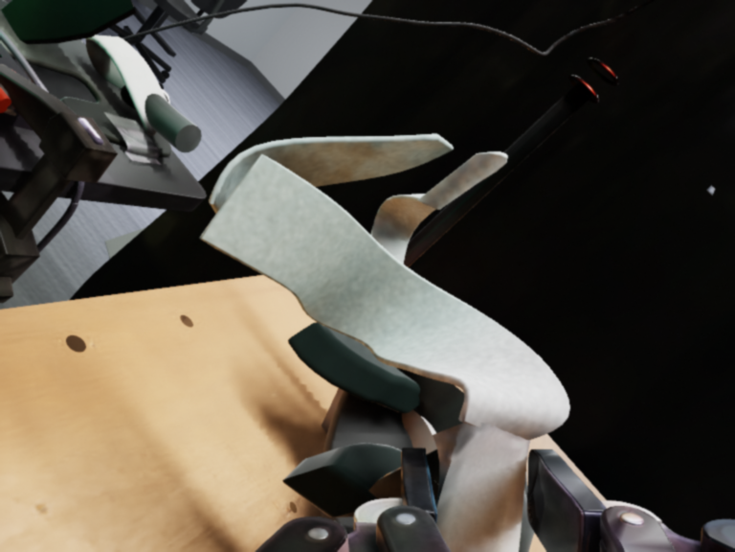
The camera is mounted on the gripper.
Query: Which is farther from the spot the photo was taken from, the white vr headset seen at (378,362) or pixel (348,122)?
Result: Pixel (348,122)
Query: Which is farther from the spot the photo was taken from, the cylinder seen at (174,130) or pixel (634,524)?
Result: The cylinder seen at (174,130)
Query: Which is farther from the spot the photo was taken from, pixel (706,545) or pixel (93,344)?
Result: Pixel (93,344)
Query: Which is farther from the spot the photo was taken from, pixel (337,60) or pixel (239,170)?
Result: Pixel (337,60)
